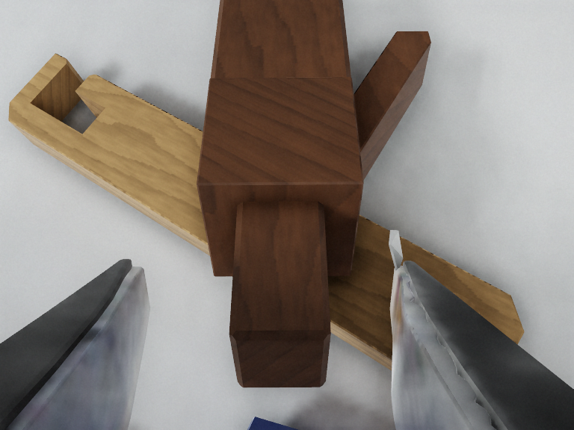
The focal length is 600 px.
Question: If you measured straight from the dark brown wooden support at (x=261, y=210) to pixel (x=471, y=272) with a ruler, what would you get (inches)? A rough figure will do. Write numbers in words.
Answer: Two inches.

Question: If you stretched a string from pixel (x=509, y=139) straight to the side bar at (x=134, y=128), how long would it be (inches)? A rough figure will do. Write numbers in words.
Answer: Three inches.

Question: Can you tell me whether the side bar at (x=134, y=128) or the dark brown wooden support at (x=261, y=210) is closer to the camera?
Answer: The dark brown wooden support.

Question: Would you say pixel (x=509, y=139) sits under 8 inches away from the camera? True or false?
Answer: True.

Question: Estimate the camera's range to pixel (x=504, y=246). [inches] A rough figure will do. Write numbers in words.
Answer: Five inches.

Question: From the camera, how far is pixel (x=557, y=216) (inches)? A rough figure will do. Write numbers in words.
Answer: Five inches.

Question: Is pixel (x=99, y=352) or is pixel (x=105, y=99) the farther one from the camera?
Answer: Pixel (x=105, y=99).

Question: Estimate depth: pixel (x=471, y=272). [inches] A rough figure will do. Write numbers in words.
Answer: Five inches.

